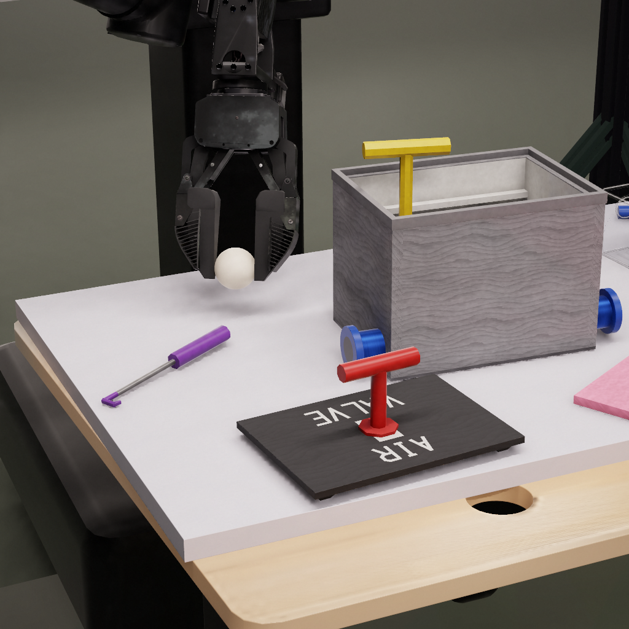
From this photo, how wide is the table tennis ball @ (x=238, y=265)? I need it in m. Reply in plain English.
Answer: To grasp the table tennis ball @ (x=238, y=265), the gripper must open about 0.04 m.
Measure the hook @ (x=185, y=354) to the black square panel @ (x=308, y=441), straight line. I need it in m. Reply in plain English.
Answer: The distance from the hook @ (x=185, y=354) to the black square panel @ (x=308, y=441) is 0.20 m.
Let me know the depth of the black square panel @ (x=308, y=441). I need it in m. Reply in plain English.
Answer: The z-distance from the camera to the black square panel @ (x=308, y=441) is 1.24 m.
